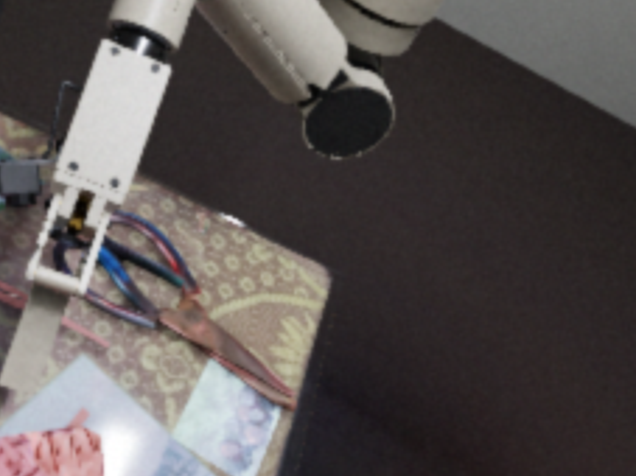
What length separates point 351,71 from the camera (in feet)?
2.322

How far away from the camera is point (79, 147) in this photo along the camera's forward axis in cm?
46.3

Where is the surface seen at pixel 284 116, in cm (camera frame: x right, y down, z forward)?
(-8.9, -30.8, 226.1)

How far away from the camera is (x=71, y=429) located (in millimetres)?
515

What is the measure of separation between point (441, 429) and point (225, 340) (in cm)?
120.9

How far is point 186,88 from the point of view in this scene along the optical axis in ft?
7.062

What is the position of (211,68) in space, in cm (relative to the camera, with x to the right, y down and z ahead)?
(-27.4, -42.9, 225.3)

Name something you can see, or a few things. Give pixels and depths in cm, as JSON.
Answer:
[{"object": "scissors", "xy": [205, 329], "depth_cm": 66.5}]

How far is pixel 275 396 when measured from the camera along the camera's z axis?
2.153 feet

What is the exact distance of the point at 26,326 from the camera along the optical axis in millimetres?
458

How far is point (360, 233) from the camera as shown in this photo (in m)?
2.087

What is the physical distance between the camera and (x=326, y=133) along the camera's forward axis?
0.732m

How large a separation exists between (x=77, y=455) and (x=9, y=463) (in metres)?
0.049
